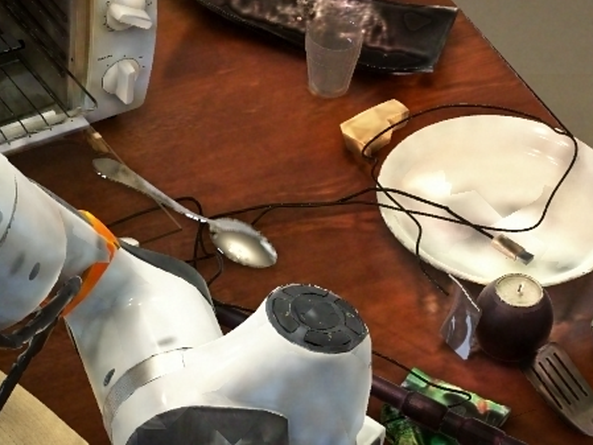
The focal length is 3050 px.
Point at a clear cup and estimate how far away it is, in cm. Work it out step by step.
Position in the image: (330, 77)
Edge pixels: (334, 16), (334, 97)
Span in pixels = 97 − 16 = 81 px
Physical span ≈ 7.4 cm
Depth = focal length × physical span ÷ span in pixels = 3050 × 7.4 ÷ 81 = 278.6 cm
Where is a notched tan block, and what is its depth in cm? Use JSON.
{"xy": [394, 110], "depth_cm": 275.0}
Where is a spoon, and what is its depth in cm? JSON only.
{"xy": [231, 239], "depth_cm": 261.1}
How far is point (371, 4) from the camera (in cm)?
287.6
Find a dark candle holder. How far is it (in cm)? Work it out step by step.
Position in the image: (507, 321)
Edge pixels: (511, 361), (518, 273)
Span in pixels = √((518 − 511)² + (361 − 273)²) = 88 px
Physical span ≈ 7.3 cm
Depth = focal length × physical span ÷ span in pixels = 3050 × 7.3 ÷ 88 = 253.0 cm
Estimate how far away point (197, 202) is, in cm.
265.7
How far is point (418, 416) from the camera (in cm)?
244.2
